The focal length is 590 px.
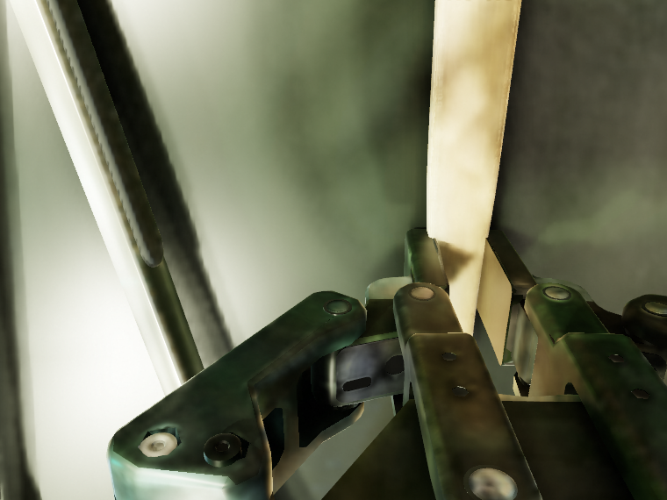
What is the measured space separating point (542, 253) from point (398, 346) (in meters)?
0.07

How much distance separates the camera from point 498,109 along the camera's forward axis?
0.476ft

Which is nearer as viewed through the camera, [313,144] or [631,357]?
[631,357]

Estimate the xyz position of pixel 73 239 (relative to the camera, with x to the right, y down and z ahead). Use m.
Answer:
(-0.077, -0.003, 0.173)

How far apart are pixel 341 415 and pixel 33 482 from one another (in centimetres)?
14.6

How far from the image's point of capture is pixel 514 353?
138 mm

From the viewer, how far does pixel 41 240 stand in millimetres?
173

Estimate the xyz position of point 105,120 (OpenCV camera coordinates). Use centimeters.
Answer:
(-5.6, -3.2, 14.3)

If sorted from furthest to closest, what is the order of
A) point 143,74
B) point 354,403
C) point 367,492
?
point 143,74, point 354,403, point 367,492

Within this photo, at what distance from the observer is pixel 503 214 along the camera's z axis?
16.9 centimetres

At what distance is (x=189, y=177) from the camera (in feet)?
0.54

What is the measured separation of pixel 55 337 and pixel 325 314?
11.0 centimetres

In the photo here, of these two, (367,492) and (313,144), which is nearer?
(367,492)

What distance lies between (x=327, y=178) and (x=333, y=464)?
0.10 m

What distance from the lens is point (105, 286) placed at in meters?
0.18

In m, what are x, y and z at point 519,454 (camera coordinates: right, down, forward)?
(0.024, 0.027, 0.077)

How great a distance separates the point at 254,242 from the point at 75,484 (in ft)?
0.38

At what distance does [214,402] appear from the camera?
93mm

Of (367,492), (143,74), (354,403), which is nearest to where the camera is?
(367,492)

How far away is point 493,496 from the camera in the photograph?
0.07m

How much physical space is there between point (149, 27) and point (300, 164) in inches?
2.05

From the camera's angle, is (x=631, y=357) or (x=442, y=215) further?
(x=442, y=215)

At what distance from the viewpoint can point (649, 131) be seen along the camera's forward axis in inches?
6.26
